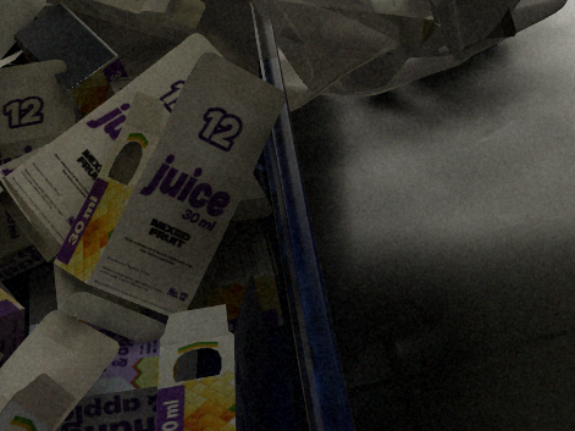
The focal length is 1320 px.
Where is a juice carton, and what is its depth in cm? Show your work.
Position in the image: (153, 200)
Edges: (100, 327), (229, 61)
Apparent size = sqrt((229 - 100)^2 + (327 - 61)^2) = 296 px
True size ≈ 16.8 cm
Distance from the camera = focal length * true size / apparent size = 1320 * 16.8 / 296 = 74.9 cm
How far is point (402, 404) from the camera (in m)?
0.780
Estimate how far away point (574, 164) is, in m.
0.993
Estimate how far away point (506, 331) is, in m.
0.830
